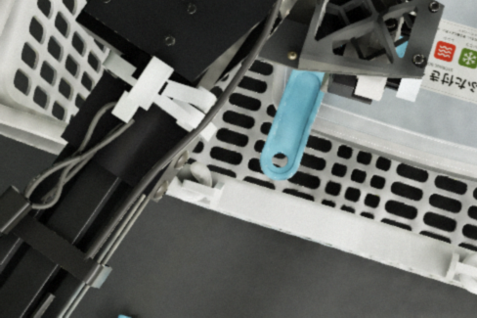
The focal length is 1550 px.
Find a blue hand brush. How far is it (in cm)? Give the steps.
Location: (286, 140)
Edge pixels: (274, 117), (310, 130)
Apparent span = √((310 − 274)² + (130 − 117)²) = 38 px
Real span ≈ 2.6 cm
Distance = focal length × real span / apparent span = 1550 × 2.6 / 38 = 106.1 cm
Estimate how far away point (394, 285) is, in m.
1.118
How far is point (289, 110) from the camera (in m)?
1.052
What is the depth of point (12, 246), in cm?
64.3
